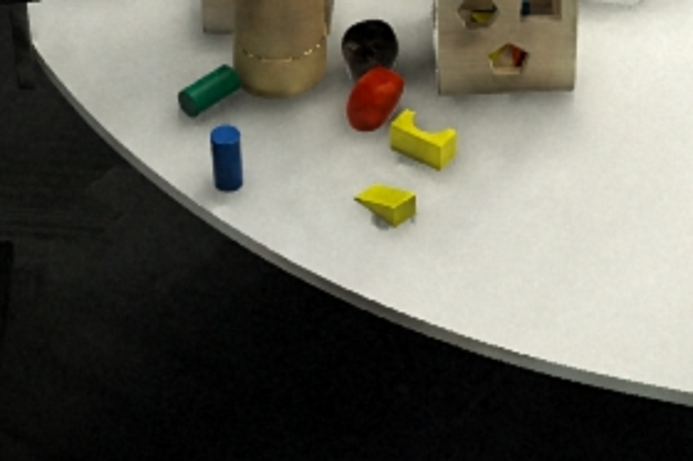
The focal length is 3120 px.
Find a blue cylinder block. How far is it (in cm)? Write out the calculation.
Pixel: (223, 162)
Opposite edges: (226, 123), (226, 192)
Span in the image = 192 - 123 = 69 px
Actual span ≈ 6.9 cm
Depth = focal length × actual span / span in the image = 3120 × 6.9 / 69 = 312.0 cm
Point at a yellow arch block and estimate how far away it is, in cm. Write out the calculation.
Pixel: (444, 142)
Opposite edges: (391, 125), (455, 154)
Span in the image = √((455 - 391)² + (154 - 125)²) = 70 px
Actual span ≈ 6.8 cm
Depth = focal length × actual span / span in the image = 3120 × 6.8 / 70 = 303.1 cm
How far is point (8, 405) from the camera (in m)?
3.782
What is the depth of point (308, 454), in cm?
368.6
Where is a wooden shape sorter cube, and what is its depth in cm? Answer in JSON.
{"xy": [550, 3], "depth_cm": 320.0}
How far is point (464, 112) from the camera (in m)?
3.086
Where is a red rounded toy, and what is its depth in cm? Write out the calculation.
Pixel: (377, 95)
Opposite edges: (358, 131), (389, 69)
Span in the image = √((389 - 358)² + (131 - 69)²) = 69 px
Actual span ≈ 6.8 cm
Depth = focal length × actual span / span in the image = 3120 × 6.8 / 69 = 307.5 cm
